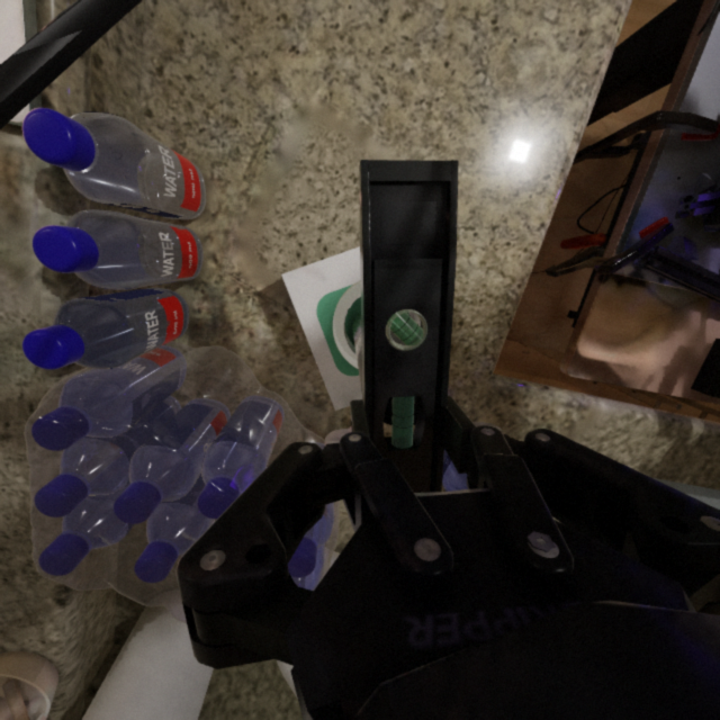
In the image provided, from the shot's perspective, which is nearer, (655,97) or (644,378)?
(644,378)

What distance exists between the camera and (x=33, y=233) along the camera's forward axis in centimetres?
27.2

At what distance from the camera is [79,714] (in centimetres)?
47.5

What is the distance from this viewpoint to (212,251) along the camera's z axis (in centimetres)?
39.3

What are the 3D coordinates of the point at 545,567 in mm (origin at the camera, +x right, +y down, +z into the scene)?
(38, 43, 68)

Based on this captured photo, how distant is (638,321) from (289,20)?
582 millimetres

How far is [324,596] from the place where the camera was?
69mm

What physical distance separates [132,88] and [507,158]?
1.315ft

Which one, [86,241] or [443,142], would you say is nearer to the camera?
[86,241]

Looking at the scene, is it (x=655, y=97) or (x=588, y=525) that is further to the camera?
(x=655, y=97)

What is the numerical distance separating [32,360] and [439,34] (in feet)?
1.56

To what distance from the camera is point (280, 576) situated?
0.07 metres

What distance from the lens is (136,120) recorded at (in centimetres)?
34.8

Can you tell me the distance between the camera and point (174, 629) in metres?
0.48

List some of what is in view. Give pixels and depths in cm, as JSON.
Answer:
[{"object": "black spirit level", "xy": [421, 232], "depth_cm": 14.0}, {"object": "blue capped water bottle", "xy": [129, 260], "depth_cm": 26.4}]

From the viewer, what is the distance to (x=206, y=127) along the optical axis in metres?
0.36

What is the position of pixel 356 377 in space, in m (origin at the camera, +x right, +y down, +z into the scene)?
(-0.004, 0.020, 0.377)

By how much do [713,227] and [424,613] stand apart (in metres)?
0.61
